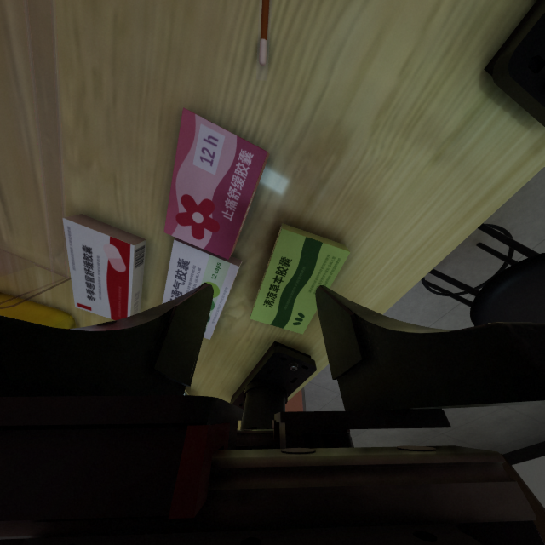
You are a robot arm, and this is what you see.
<question>How far would I have to move to get from the green pill box at column 300, row 278 to the spot at column 165, row 97 in a straight line? Tell me briefly.</question>
<answer>Roughly 19 cm in a straight line.</answer>
<question>Depth of the spot at column 208, row 281 minus depth of the cotton swab at column 262, row 28? Tell me briefly.</question>
<answer>About 9 cm.</answer>
<question>How far is the spot at column 165, row 97 from where the picture was taken? Tell me briefly.</question>
<answer>Maybe 15 cm.</answer>
<question>Which lies at a shorter distance from the camera: the green pill box at column 300, row 278 or the spot at column 542, row 260? Answer in a sentence.</question>
<answer>I'd say the green pill box at column 300, row 278.</answer>
<question>In this image, which is closer: the spot at column 449, row 306 or the spot at column 118, row 234? Tell me briefly.</question>
<answer>Looks like the spot at column 118, row 234.</answer>
<question>Which one is closer up, the spot at column 396, row 482 or the spot at column 532, row 207? Answer in a sentence.</question>
<answer>The spot at column 396, row 482 is closer.</answer>
